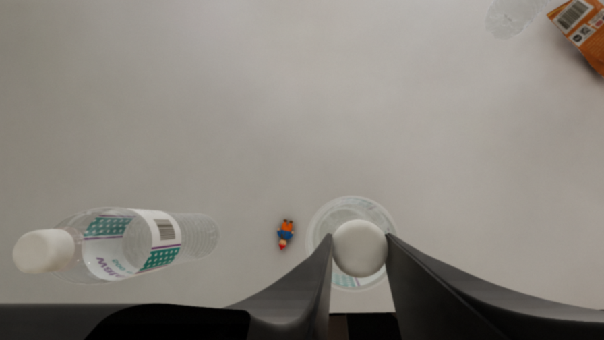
The toy man at pixel <286, 232> — depth? Round it.
Around 34 cm.

The water bottle at pixel <189, 237> - right of the hand or not? Yes or no?
No.

I'd like the distance from the camera to the water bottle at pixel <189, 237>. Round it.
Around 27 cm.

